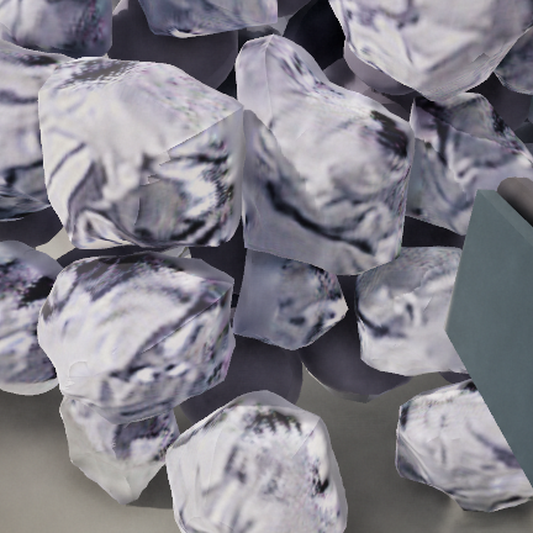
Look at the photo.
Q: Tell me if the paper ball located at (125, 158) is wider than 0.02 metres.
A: yes
